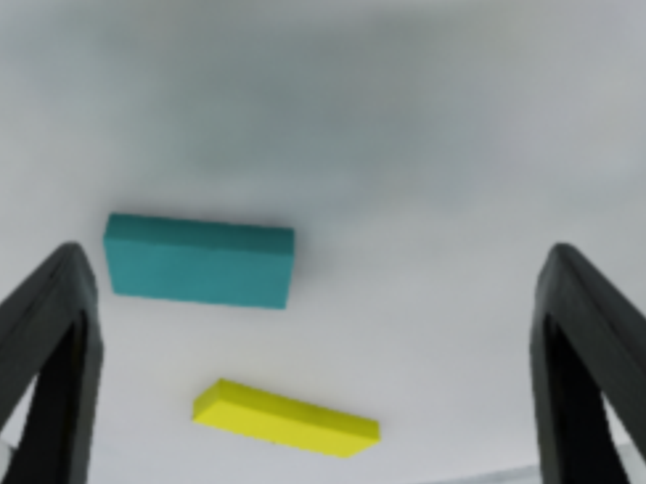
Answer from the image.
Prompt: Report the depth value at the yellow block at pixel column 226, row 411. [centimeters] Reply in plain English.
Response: Seen from the camera, the yellow block at pixel column 226, row 411 lies at a depth of 28.8 cm.

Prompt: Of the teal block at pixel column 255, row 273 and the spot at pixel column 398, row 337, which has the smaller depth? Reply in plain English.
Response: Depth-wise, of the teal block at pixel column 255, row 273 and the spot at pixel column 398, row 337, the nearer is the teal block at pixel column 255, row 273.

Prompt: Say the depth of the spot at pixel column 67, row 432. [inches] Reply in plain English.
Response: From the viewpoint of this photo, the spot at pixel column 67, row 432 is 3.9 in away.

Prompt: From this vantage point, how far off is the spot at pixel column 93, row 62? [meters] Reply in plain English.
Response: The camera sees the spot at pixel column 93, row 62 at a depth of 0.154 m.

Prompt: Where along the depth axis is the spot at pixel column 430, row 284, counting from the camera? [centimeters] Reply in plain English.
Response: From the lens, the spot at pixel column 430, row 284 is about 23.4 cm away.

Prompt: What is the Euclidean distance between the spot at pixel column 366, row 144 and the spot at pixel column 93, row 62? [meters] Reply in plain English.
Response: distance from the spot at pixel column 366, row 144 to the spot at pixel column 93, row 62 is roughly 0.081 m

